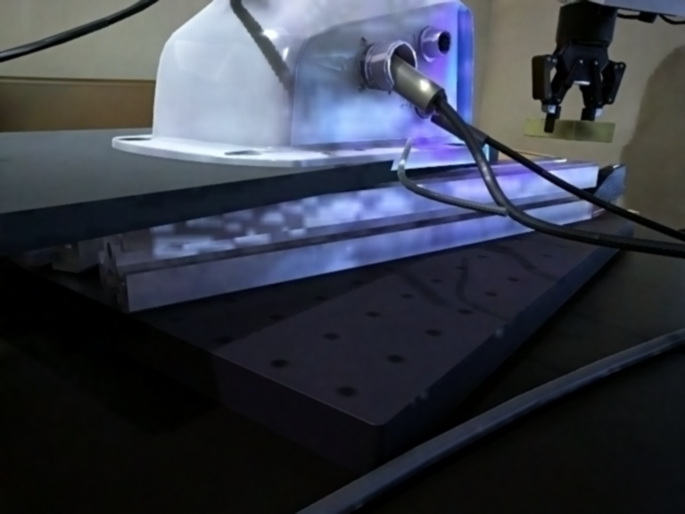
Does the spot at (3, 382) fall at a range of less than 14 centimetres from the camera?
Nope

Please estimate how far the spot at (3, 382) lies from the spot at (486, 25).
158 centimetres

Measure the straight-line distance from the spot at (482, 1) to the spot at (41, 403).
158 centimetres

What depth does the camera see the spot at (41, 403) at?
17 centimetres

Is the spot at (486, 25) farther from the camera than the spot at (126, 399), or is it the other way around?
The spot at (486, 25)

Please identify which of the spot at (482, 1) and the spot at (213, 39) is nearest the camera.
The spot at (213, 39)

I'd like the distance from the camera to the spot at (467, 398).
18 centimetres

